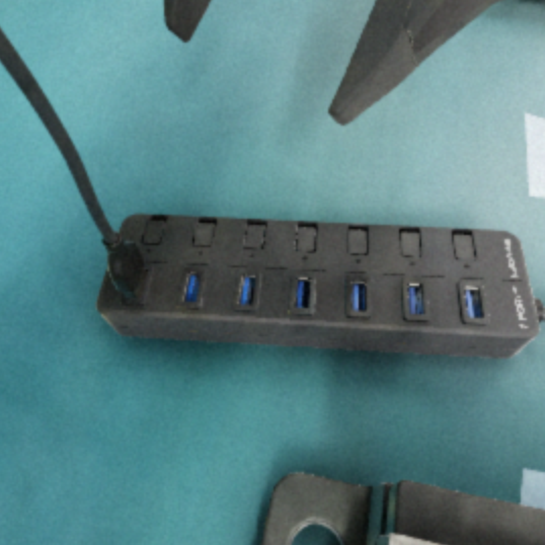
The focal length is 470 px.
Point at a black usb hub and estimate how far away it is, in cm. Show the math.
Location: (471, 294)
Edges: (316, 348), (324, 223)
Size in the image = sqrt((324 - 316)**2 + (348 - 223)**2) = 125 px
Actual size ~ 5.0 cm
Distance = focal length * actual size / size in the image = 470 * 5.0 / 125 = 18.8 cm
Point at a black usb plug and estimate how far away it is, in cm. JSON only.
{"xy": [128, 274], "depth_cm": 15.8}
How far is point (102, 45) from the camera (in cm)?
29.4
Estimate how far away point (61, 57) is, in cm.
28.8
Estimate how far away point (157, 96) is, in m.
0.269
